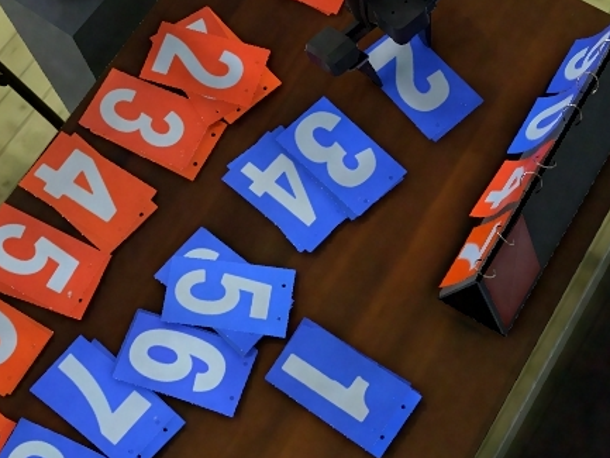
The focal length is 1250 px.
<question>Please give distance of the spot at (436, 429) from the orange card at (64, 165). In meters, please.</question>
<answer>approximately 0.53 m</answer>
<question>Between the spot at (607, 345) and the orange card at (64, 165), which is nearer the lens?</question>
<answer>the orange card at (64, 165)</answer>
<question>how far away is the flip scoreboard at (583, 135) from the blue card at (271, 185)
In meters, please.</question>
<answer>approximately 0.37 m</answer>
